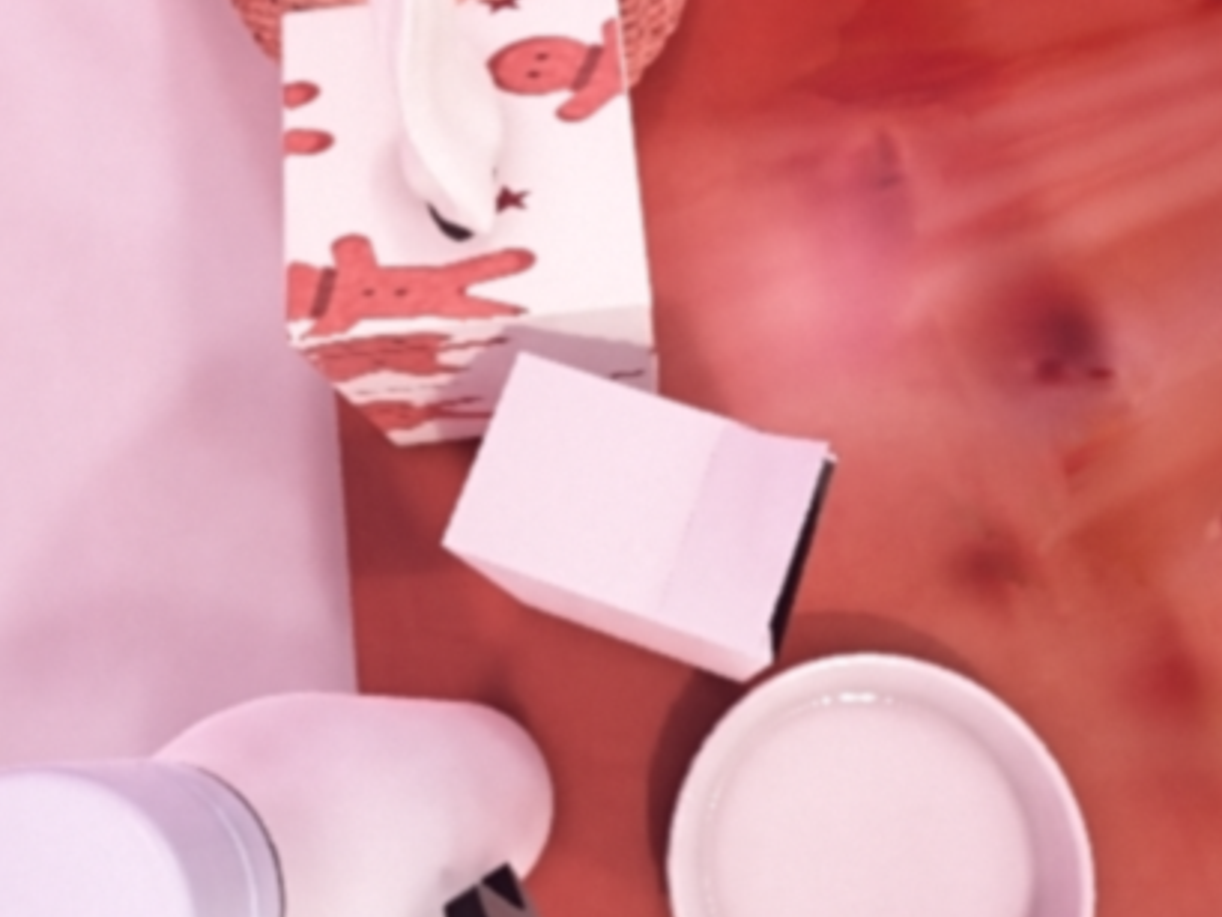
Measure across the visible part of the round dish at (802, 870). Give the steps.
True size ~ 13.8 cm
Edge pixels: (669, 881), (1092, 881)
Apparent size = 1092 - 669 = 423 px
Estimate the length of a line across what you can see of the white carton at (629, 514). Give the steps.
True size ~ 8.8 cm
Edge pixels: (472, 467), (803, 568)
Apparent size = sqrt((803 - 472)**2 + (568 - 467)**2) = 346 px
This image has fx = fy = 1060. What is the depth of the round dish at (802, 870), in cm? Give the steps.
Depth = focal length * true size / apparent size = 1060 * 13.8 / 423 = 34.6 cm
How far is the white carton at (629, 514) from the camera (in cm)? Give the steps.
Depth = focal length * true size / apparent size = 1060 * 8.8 / 346 = 27.0 cm
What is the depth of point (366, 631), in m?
0.41
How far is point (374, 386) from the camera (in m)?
0.35
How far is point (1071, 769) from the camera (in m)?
0.38
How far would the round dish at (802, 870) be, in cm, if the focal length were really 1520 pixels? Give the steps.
Depth = focal length * true size / apparent size = 1520 * 13.8 / 423 = 49.6 cm
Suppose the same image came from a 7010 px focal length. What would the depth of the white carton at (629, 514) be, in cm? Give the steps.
Depth = focal length * true size / apparent size = 7010 * 8.8 / 346 = 178.3 cm
